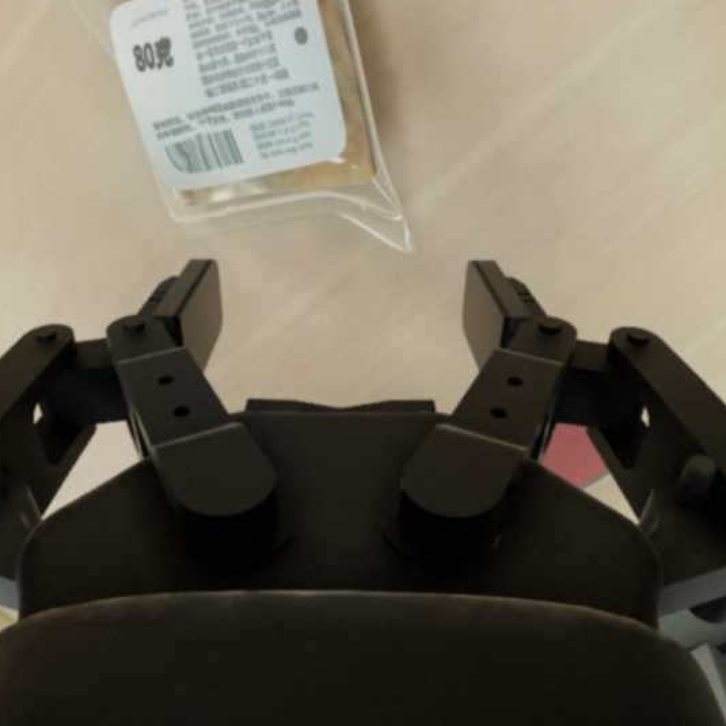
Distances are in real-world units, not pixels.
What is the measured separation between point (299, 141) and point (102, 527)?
0.447 ft

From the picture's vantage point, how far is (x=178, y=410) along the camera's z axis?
7.8cm

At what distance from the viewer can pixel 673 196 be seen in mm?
233

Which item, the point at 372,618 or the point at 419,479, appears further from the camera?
the point at 419,479

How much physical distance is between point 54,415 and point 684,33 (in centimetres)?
26.7

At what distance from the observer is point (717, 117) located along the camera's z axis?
20.7 cm

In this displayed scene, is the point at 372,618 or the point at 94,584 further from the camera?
the point at 94,584

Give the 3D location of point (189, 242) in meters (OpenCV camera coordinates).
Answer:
(-0.079, -0.053, 0.240)

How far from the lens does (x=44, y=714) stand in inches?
0.94

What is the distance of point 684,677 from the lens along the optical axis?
0.102 ft

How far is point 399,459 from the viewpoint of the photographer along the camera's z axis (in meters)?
0.079

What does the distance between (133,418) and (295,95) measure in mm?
114

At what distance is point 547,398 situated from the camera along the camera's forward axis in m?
0.081

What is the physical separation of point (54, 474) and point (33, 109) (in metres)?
0.185

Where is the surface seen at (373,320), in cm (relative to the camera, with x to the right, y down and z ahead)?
(0.5, -2.0, 27.0)

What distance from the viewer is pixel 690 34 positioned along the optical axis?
183mm

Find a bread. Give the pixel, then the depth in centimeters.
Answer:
(255, 14), 13.8 centimeters

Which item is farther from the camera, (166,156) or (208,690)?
(166,156)
